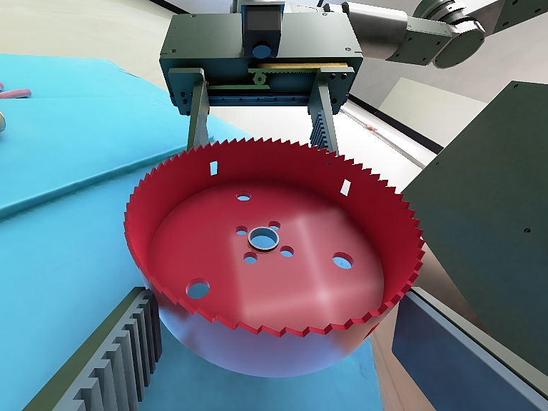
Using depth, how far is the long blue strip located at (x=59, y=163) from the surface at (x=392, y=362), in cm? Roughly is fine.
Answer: 33 centimeters
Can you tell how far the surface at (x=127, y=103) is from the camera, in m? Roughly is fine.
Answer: 0.29 meters
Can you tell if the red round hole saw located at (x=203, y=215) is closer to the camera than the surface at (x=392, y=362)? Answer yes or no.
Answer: yes
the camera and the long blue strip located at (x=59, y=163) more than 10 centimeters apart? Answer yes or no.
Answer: yes
